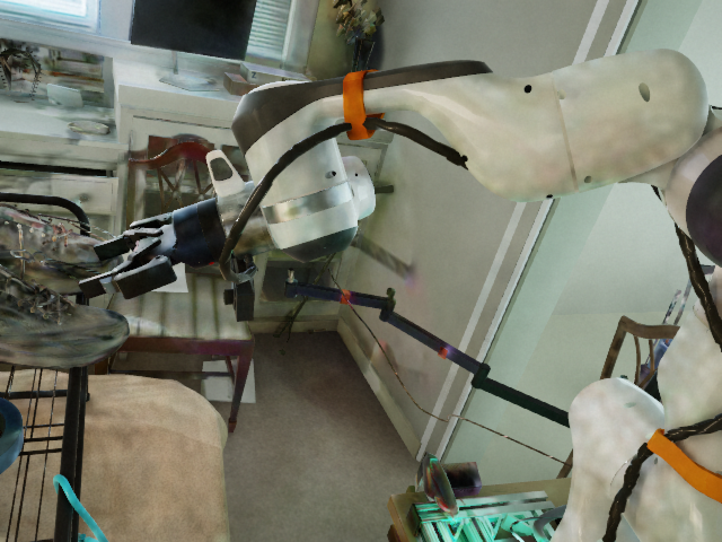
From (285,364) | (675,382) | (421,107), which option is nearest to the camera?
(421,107)

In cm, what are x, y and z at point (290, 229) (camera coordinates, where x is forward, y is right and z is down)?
(55.4, -7.0, -4.1)

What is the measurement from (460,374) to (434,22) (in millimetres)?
1340

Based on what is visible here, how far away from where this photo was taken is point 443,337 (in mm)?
2062

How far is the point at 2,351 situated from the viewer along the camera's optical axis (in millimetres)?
655

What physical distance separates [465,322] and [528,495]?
3.147 feet

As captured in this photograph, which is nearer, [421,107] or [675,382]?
[421,107]

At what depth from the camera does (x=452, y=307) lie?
2.015m

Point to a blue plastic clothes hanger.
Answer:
(99, 539)

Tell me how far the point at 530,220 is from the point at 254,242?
1.221m

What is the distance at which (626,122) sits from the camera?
433 mm

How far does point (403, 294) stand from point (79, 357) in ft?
5.659

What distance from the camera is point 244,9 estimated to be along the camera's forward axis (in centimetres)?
211.7

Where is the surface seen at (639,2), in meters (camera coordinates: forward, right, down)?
(1.412, 0.708, -0.682)

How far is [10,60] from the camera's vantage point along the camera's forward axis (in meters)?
2.020

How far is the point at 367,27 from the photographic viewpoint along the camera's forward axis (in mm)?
2265

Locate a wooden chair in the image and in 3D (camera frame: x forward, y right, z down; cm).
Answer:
[624, 328], at (165.7, 78.6, 17.0)

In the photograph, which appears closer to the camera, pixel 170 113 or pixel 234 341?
pixel 234 341

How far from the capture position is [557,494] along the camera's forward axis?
1.097 metres

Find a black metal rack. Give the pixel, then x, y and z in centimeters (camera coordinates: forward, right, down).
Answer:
(73, 426), at (60.6, -31.3, 16.9)
